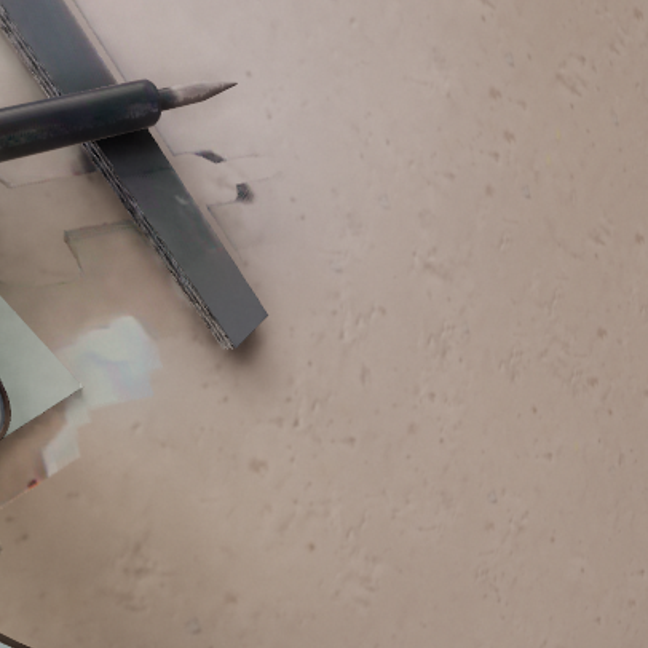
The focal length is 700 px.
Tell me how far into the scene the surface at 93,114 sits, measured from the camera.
0.214 meters
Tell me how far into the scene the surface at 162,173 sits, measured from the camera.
0.239 meters
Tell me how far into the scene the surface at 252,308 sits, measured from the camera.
0.255 meters
